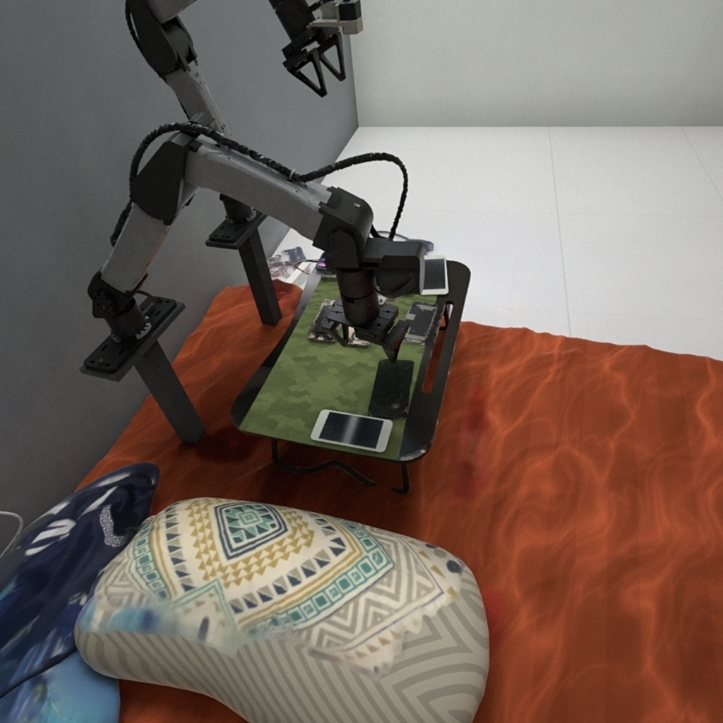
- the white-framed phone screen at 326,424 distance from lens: 890 mm.
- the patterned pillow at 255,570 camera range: 767 mm.
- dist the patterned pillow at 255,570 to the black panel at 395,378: 422 mm.
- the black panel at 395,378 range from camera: 953 mm.
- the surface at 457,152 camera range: 2383 mm.
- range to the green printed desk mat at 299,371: 1000 mm.
